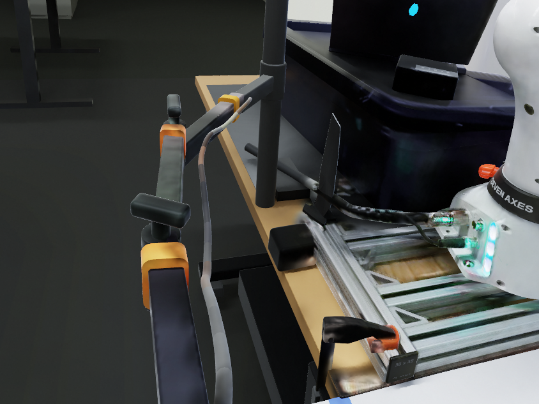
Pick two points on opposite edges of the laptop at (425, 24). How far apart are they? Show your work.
Real size ≈ 30.3 cm
Edge pixels: (332, 12), (482, 32)
Size in the image = √((482 − 332)² + (32 − 12)²) = 151 px
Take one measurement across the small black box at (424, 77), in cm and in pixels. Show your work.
Real size ≈ 10.9 cm
Edge pixels: (395, 72), (457, 84)
Size in the image = √((457 − 395)² + (84 − 72)²) = 63 px
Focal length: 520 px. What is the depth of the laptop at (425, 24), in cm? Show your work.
Distance = focal length × real size ÷ size in the image = 520 × 30.3 ÷ 151 = 104.3 cm
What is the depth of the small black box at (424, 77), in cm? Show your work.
Distance = focal length × real size ÷ size in the image = 520 × 10.9 ÷ 63 = 90.0 cm
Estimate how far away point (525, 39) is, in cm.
54.1
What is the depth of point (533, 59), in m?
0.543
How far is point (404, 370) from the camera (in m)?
0.603
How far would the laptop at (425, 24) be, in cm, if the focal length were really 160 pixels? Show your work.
Distance = focal length × real size ÷ size in the image = 160 × 30.3 ÷ 151 = 32.1 cm
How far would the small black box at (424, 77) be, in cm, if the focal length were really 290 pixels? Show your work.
Distance = focal length × real size ÷ size in the image = 290 × 10.9 ÷ 63 = 50.2 cm
